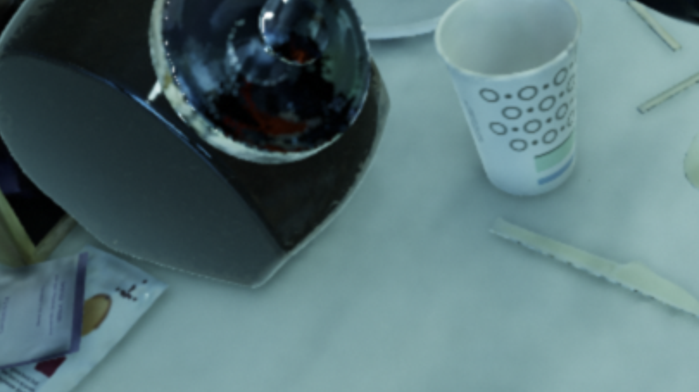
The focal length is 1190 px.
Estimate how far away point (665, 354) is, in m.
0.664
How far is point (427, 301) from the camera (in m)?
0.712
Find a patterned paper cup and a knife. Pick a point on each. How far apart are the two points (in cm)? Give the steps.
Patterned paper cup: pixel (534, 135), depth ≈ 72.3 cm
Knife: pixel (656, 284), depth ≈ 69.7 cm
Offset in the image plane ≈ 11.1 cm
Depth offset = 72.3 - 69.7 = 2.6 cm
Total distance = √(offset in the image plane² + depth offset²) = √(11.1² + 2.6²) = 11.4 cm
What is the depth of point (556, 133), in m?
0.732
